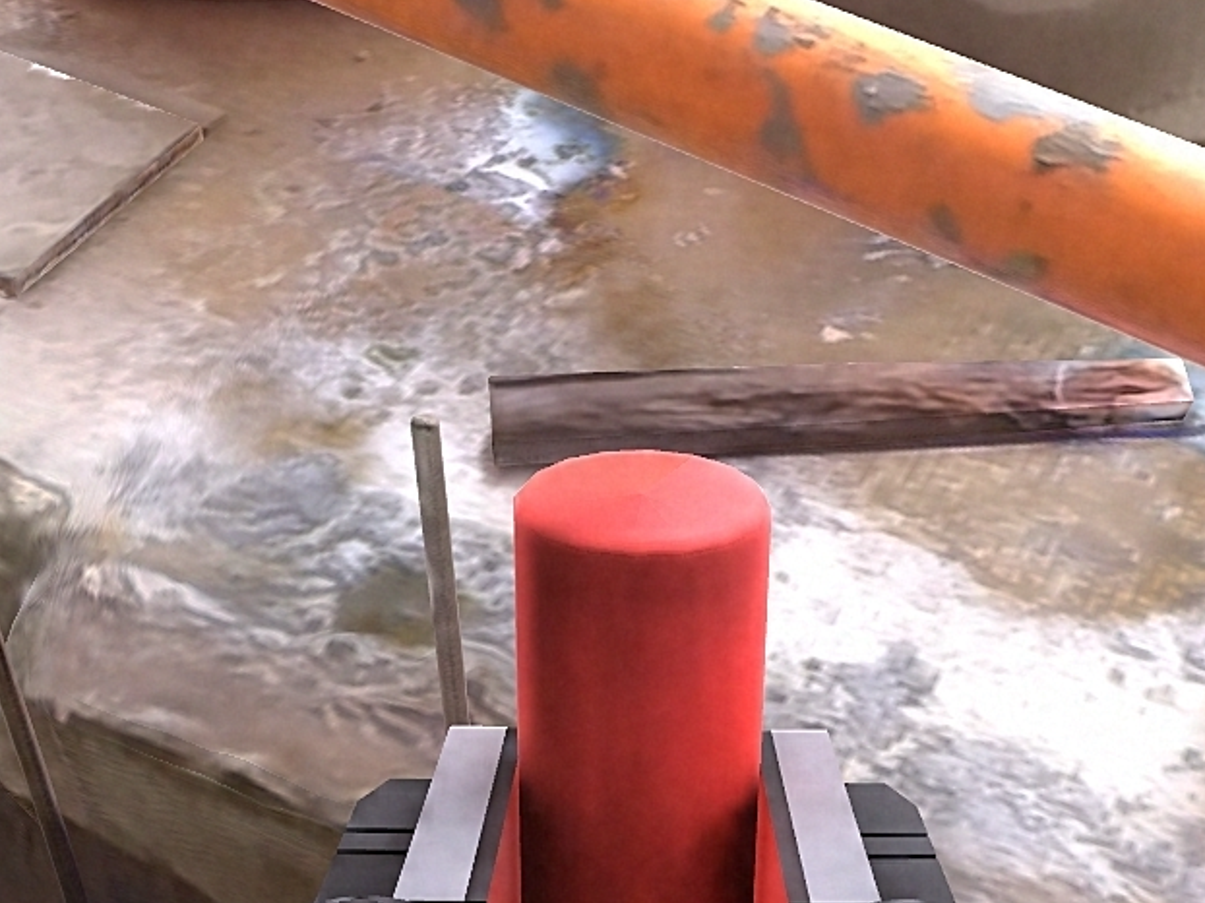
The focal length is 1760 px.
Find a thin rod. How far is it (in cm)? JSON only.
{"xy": [442, 597], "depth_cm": 69.9}
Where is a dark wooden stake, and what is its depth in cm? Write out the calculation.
Position in the image: (1021, 398)
Edges: (490, 421), (1187, 380)
Size in the image = sqrt((1187 - 490)^2 + (421 - 380)^2) = 698 px
Physical size ≈ 43.9 cm
Depth = focal length * physical size / size in the image = 1760 * 43.9 / 698 = 110.7 cm
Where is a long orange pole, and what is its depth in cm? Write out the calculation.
Position in the image: (626, 45)
Edges: (792, 197), (865, 20)
Size in the image = sqrt((865 - 792)^2 + (197 - 20)^2) = 191 px
Physical size ≈ 8.1 cm
Depth = focal length * physical size / size in the image = 1760 * 8.1 / 191 = 74.6 cm
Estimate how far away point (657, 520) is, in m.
0.14
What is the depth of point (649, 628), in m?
0.13
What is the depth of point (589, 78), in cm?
78.1
